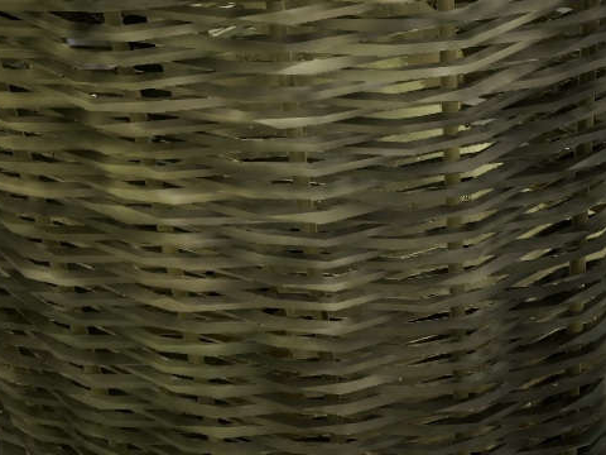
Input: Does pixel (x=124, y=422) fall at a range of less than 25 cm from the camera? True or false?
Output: False.
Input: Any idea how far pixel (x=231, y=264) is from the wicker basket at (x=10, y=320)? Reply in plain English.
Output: Looks like 6.6 cm.
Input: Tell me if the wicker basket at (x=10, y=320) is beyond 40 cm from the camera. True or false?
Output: True.
